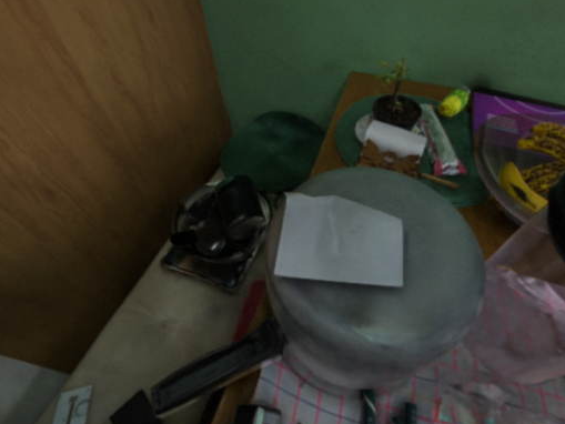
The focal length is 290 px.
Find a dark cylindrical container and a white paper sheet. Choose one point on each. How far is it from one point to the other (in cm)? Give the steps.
Dark cylindrical container: at (238, 199), depth ≈ 68.9 cm
White paper sheet: at (341, 246), depth ≈ 26.6 cm
Offset across the image ≈ 21.3 cm
Depth offset = 68.9 - 26.6 = 42.3 cm
Total distance = sqrt(offset across the image^2 + depth offset^2) = sqrt(21.3^2 + 42.3^2) = 47.4 cm
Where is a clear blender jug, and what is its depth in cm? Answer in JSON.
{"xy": [537, 323], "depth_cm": 27.1}
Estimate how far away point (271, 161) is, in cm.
99.0
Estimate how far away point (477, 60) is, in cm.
76.5
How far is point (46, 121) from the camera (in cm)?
51.0
